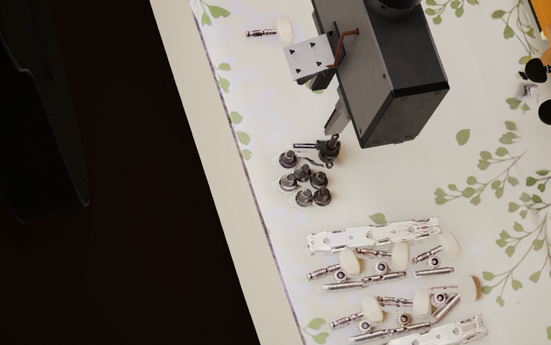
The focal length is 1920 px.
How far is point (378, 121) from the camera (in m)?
1.354
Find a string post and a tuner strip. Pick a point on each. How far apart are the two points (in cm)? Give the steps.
String post: pixel (425, 274), depth ≈ 152.1 cm
Tuner strip: pixel (429, 338), depth ≈ 150.1 cm
Difference in the image plane ≈ 4.9 cm
Depth difference = 152.1 − 150.1 = 2.0 cm
Straight-line distance = √(difference in the image plane² + depth difference²) = √(4.9² + 2.0²) = 5.3 cm
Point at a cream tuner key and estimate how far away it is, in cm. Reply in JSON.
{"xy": [451, 244], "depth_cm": 153.3}
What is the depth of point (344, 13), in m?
1.379
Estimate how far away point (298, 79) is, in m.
1.405
